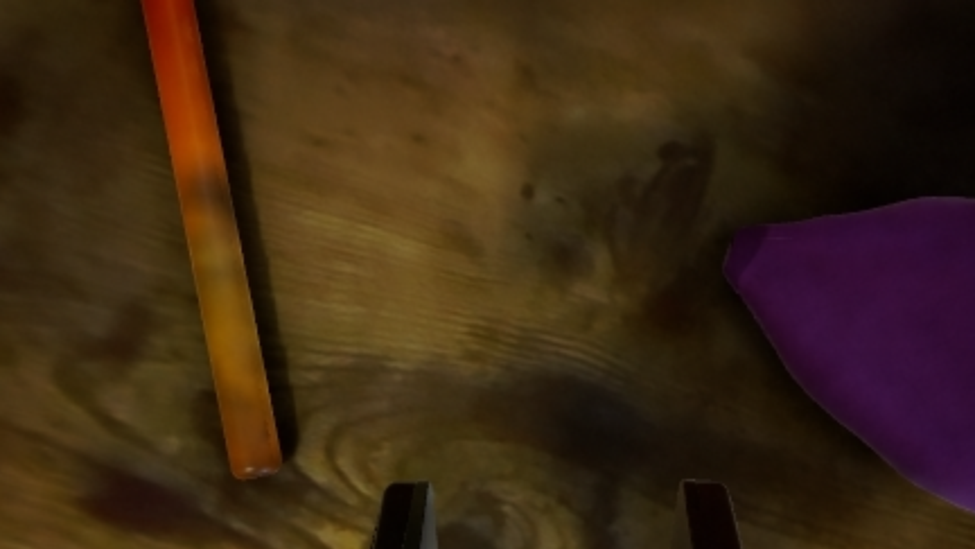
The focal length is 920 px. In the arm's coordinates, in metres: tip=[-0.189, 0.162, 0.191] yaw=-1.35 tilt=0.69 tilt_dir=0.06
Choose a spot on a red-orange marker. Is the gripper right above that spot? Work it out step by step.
Red-orange marker: at (217, 260)
Going straight down, the gripper lands at: (500, 476)
Gap right in the picture: about -0.069 m
Gap up in the picture: about 0.053 m
Picture right, in the arm's axes = (cos(yaw), sin(yaw)) = (cos(-1.35), sin(-1.35)) = (0.219, -0.976)
Picture up, in the arm's axes = (-sin(yaw), cos(yaw)) = (0.976, 0.219)
Move = gap right * picture right + gap up * picture up = -0.069 * (0.219, -0.976) + 0.053 * (0.976, 0.219) = (0.037, 0.079) m
Goal = tip + move = (-0.189, 0.162) + (0.037, 0.079) = (-0.152, 0.241) m
Distance to move = sqrt(0.037^2 + 0.079^2) = 0.087 m
Lined up (within 0.02 m)? 0.087 >= 0.02, so no
